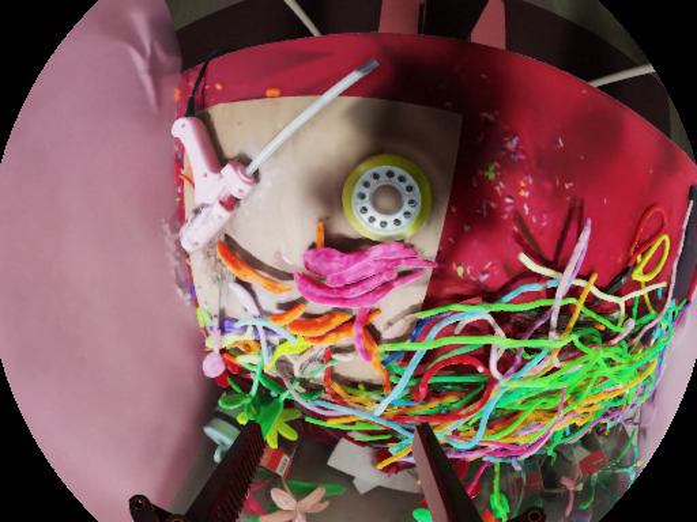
Estimate the camera's range to the green plant at pixel [271, 411]. I need it in m. Number only.
0.258
If I'm looking through this camera, how far away is the short orange petal at pixel [278, 320] in m? Number only.
0.231
Given 0.51 m, is the orange strip at pixel [305, 325] nearer the camera than that? Return a boolean.
True
What's the 3D distance the green plant at pixel [271, 411] to the orange strip at pixel [305, 325] in m? Number only.
0.137
Checking: how far is the curved pink strip at pixel [362, 287] from the short orange petal at pixel [278, 320] in m? Number only.
0.092
Need depth of the curved pink strip at pixel [362, 287] from the camera. I need it in m. Number only.
0.201
